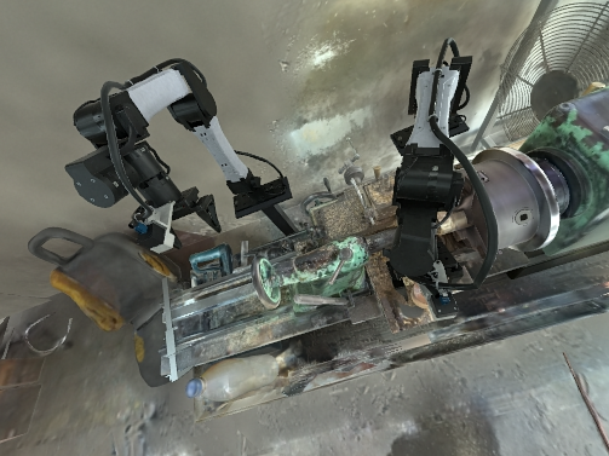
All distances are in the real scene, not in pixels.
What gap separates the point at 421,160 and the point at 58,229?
1916 mm

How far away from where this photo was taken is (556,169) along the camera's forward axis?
414mm

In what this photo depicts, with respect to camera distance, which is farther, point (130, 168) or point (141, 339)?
point (141, 339)

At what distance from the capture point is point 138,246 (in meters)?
1.643

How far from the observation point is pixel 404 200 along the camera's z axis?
38.4cm

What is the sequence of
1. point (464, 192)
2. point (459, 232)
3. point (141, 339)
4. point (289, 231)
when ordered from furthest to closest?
point (141, 339) → point (289, 231) → point (459, 232) → point (464, 192)

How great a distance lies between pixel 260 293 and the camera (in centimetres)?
49.4

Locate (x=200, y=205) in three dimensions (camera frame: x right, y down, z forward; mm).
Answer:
(-190, -42, 458)

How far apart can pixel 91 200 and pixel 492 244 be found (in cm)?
54.1

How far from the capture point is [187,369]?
64.3cm

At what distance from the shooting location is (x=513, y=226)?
0.407 metres

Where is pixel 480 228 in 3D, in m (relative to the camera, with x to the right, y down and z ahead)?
(0.329, 0.000, 0.456)

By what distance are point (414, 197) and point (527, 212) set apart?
0.205 m

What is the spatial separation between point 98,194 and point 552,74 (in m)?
1.556

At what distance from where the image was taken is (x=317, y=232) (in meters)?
0.599

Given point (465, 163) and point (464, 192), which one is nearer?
point (465, 163)

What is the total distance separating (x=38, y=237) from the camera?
1399 mm
